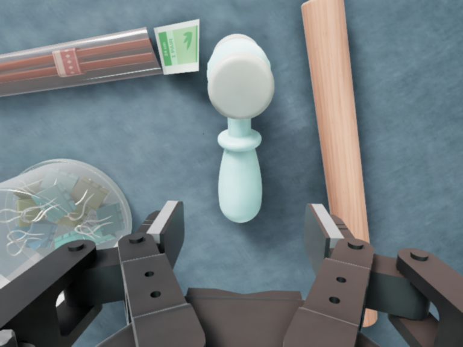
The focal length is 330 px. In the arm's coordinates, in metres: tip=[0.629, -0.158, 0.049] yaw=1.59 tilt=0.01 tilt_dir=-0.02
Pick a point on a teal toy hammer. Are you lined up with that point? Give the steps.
Teal toy hammer: pixel (234, 58)
Spot straight below the gripper: (244, 181)
Offset right in the image ≈ -0.006 m
Offset up in the image ≈ 0.075 m
Image right, in the arm's axes = (cos(yaw), sin(yaw)) = (cos(1.59), sin(1.59)) = (-0.019, 1.000)
Image up, in the arm's axes = (-sin(yaw), cos(yaw)) = (-1.000, -0.019)
Move = offset right × image right + offset up × image up = -0.006 × (-0.019, 1.000) + 0.075 × (-1.000, -0.019) = (-0.075, -0.007) m
New position = tip + move = (0.629, -0.158) + (-0.075, -0.007) = (0.554, -0.165) m
Length of the move = √((-0.075)² + (-0.007)²) = 0.075 m
Lined up (within 0.02 m)? 0.075 ≥ 0.02, so no
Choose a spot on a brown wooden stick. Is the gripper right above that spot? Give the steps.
Brown wooden stick: pixel (333, 119)
Spot straight below the gripper: (244, 181)
Offset right in the image ≈ 0.057 m
Offset up in the image ≈ 0.040 m
Image right, in the arm's axes = (cos(yaw), sin(yaw)) = (cos(1.59), sin(1.59)) = (-0.019, 1.000)
Image up, in the arm's axes = (-sin(yaw), cos(yaw)) = (-1.000, -0.019)
Move = offset right × image right + offset up × image up = 0.057 × (-0.019, 1.000) + 0.040 × (-1.000, -0.019) = (-0.041, 0.056) m
New position = tip + move = (0.629, -0.158) + (-0.041, 0.056) = (0.588, -0.102) m
Length of the move = √((-0.041)² + 0.056²) = 0.069 m
Lined up (within 0.02 m)? 0.069 ≥ 0.02, so no
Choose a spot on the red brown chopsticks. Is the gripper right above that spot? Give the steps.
Red brown chopsticks: pixel (53, 74)
Spot straight below the gripper: (244, 181)
Offset right in the image ≈ -0.133 m
Offset up in the image ≈ 0.067 m
Image right, in the arm's axes = (cos(yaw), sin(yaw)) = (cos(1.59), sin(1.59)) = (-0.019, 1.000)
Image up, in the arm's axes = (-sin(yaw), cos(yaw)) = (-1.000, -0.019)
Move = offset right × image right + offset up × image up = -0.133 × (-0.019, 1.000) + 0.067 × (-1.000, -0.019) = (-0.064, -0.134) m
New position = tip + move = (0.629, -0.158) + (-0.064, -0.134) = (0.565, -0.292) m
Length of the move = √((-0.064)² + (-0.134)²) = 0.148 m
Lined up (within 0.02 m)? 0.148 ≥ 0.02, so no
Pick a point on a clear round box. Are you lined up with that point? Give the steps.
Clear round box: pixel (87, 166)
Spot straight below the gripper: (244, 181)
Offset right in the image ≈ -0.119 m
Offset up in the image ≈ 0.000 m
Image right, in the arm's axes = (cos(yaw), sin(yaw)) = (cos(1.59), sin(1.59)) = (-0.019, 1.000)
Image up, in the arm's axes = (-sin(yaw), cos(yaw)) = (-1.000, -0.019)
Move = offset right × image right + offset up × image up = -0.119 × (-0.019, 1.000) + 0.000 × (-1.000, -0.019) = (0.002, -0.119) m
New position = tip + move = (0.629, -0.158) + (0.002, -0.119) = (0.631, -0.277) m
Length of the move = √(0.002² + (-0.119)²) = 0.119 m
Lined up (within 0.02 m)? 0.119 ≥ 0.02, so no
